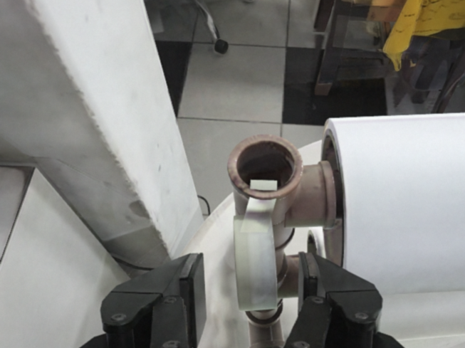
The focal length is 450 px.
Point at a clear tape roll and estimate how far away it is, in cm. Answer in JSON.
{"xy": [253, 279], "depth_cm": 17.7}
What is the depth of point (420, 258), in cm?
21.1
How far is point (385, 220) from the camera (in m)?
0.204
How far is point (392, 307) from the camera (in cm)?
30.5
